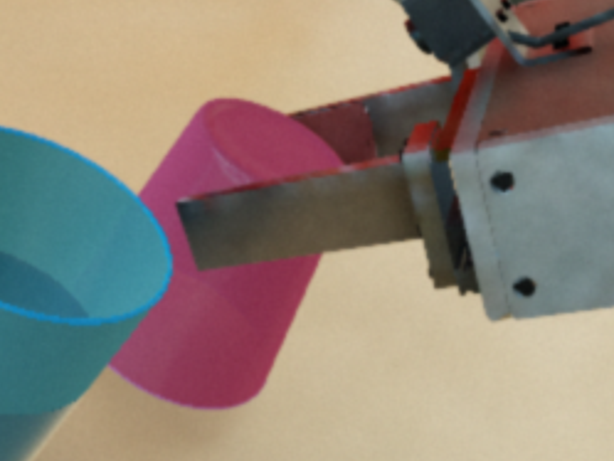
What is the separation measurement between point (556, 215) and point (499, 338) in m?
0.275

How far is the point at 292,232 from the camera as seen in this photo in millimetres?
300

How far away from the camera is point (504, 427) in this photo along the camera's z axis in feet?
1.470

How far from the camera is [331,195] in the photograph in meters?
0.292

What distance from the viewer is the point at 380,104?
35.5 centimetres

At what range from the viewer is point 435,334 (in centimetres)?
48.2

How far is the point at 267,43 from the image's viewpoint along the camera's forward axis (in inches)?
26.23

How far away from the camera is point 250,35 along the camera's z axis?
662 millimetres

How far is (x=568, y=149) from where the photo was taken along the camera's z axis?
0.235 metres

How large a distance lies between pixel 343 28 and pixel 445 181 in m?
0.501

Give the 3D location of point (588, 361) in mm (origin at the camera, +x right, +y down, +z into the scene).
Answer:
(140, 66, 536)

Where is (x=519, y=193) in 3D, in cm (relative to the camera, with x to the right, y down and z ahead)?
(4.7, -0.8, 24.1)

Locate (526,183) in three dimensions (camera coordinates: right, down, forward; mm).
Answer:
(48, -10, 240)

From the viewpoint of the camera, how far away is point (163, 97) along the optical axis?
53.7cm
